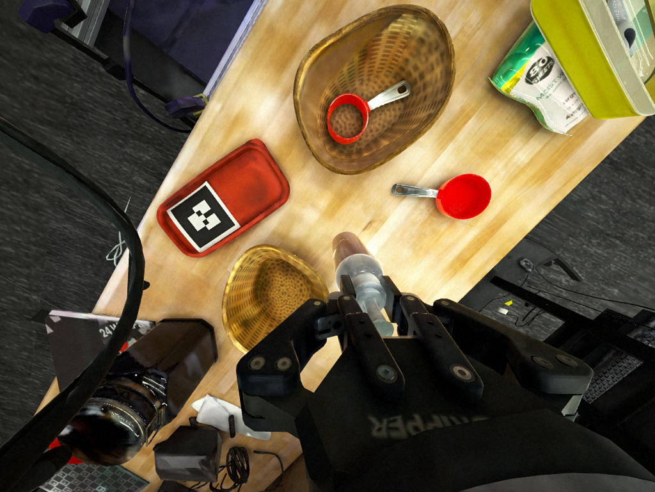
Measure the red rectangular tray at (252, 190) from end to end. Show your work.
True size: about 24.3 cm
Endpoints: (169, 237), (278, 165)
Apparent size = sqrt((278 - 169)^2 + (237 - 165)^2) = 131 px
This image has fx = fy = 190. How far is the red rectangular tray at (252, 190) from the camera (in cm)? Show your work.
Depth = focal length * true size / apparent size = 190 * 24.3 / 131 = 35.2 cm
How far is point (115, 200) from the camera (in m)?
1.313
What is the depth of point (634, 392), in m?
0.599
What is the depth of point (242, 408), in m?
0.076
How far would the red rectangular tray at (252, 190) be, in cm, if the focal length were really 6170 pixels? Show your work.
Depth = focal length * true size / apparent size = 6170 * 24.3 / 131 = 1144.5 cm
